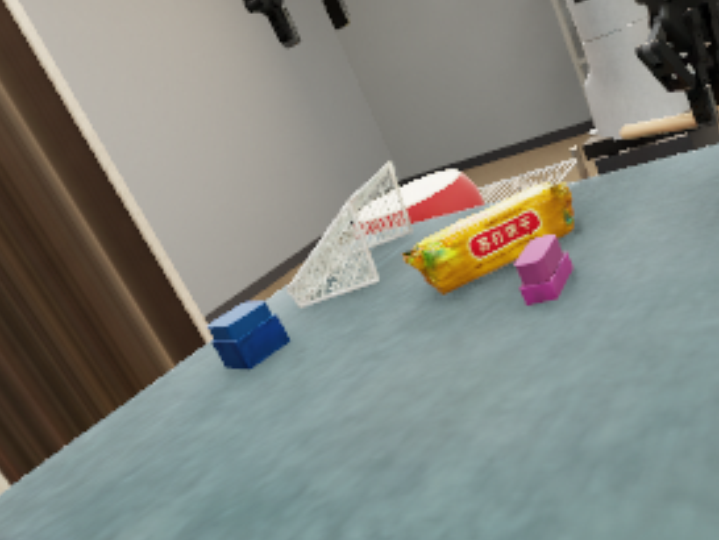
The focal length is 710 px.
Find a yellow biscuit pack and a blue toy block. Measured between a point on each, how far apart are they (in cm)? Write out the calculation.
Yellow biscuit pack: pixel (475, 254), depth ≈ 74.9 cm
Blue toy block: pixel (246, 346), depth ≈ 80.7 cm
Difference across the image ≈ 27.6 cm
Depth difference = 80.7 - 74.9 = 5.8 cm
Straight-line distance = sqrt(difference across the image^2 + depth difference^2) = sqrt(27.6^2 + 5.8^2) = 28.2 cm
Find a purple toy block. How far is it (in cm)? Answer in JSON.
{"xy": [543, 275], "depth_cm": 62.2}
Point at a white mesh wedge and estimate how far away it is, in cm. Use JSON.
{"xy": [322, 262], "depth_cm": 106.3}
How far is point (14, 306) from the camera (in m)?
1.09
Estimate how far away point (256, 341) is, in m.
0.82
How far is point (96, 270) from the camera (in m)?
1.26
